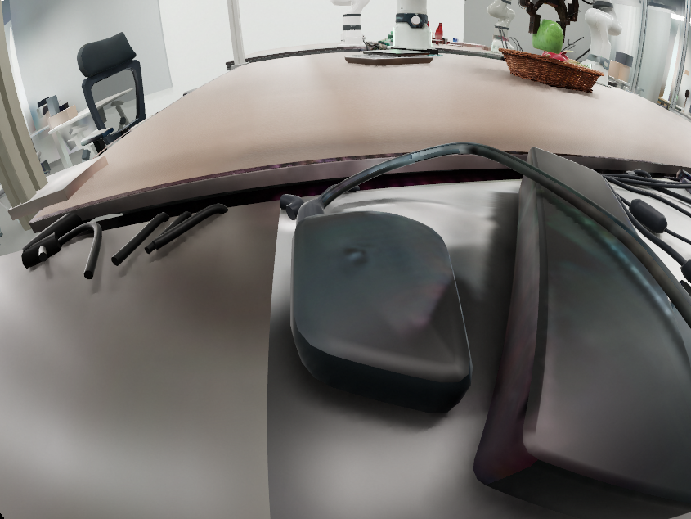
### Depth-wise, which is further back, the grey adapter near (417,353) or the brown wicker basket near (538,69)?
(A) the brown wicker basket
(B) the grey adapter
A

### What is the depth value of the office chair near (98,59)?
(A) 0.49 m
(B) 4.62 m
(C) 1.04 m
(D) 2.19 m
C

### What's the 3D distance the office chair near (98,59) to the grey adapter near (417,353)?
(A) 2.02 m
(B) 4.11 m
A

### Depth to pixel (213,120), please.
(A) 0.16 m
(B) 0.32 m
B

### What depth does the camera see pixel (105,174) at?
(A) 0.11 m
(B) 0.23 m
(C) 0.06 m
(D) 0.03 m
B

